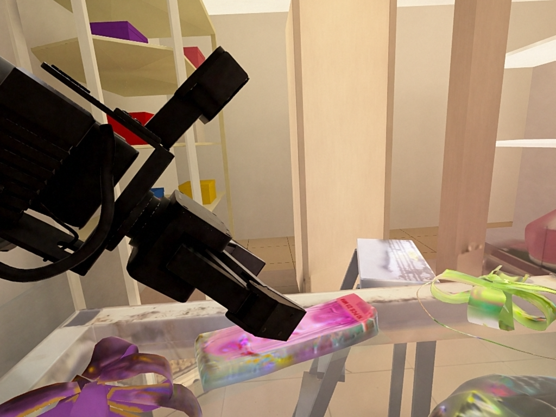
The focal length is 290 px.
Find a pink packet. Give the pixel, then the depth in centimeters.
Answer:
(228, 365), 22.5 centimeters

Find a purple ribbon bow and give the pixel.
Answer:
[130, 363]

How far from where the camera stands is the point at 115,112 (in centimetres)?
17.5

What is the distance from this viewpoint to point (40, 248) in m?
0.18

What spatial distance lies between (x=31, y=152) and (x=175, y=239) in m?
0.09

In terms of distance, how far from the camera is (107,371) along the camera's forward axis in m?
0.20

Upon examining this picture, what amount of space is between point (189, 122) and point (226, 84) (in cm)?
3.5

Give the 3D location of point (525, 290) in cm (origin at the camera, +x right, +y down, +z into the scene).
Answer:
(22.9, 7.5, 26.7)

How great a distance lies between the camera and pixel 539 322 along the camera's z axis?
263 mm

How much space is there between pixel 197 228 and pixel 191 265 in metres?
0.02

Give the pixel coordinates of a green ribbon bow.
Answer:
[500, 307]

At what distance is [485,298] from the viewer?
0.25 meters

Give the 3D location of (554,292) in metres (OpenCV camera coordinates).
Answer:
(0.256, 0.078, 0.268)

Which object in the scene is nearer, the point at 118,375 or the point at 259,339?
the point at 118,375

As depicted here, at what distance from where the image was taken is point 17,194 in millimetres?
169

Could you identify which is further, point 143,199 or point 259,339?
point 259,339

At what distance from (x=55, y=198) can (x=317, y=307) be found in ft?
0.83

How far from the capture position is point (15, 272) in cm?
15.4

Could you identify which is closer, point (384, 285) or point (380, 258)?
point (384, 285)

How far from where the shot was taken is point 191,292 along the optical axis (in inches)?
7.67
